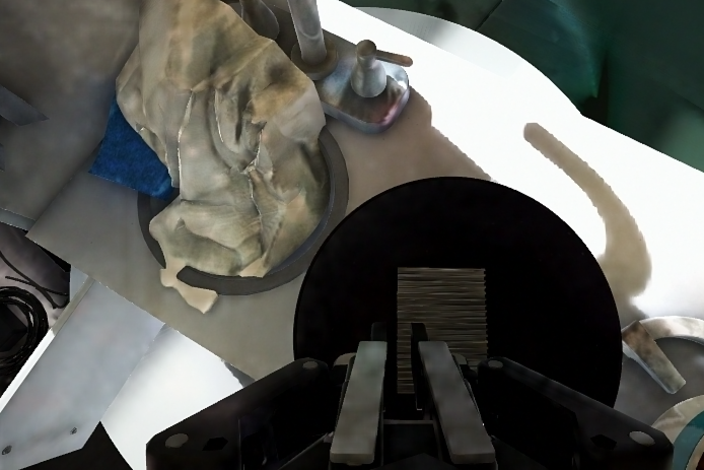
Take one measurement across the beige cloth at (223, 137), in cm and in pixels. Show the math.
True size ~ 12.6 cm
Edge pixels: (156, 154), (323, 113)
Size in the image = sqrt((323 - 156)**2 + (154 - 113)**2) = 172 px
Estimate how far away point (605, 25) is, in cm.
124.4
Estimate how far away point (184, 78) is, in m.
0.28
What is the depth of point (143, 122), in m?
0.32
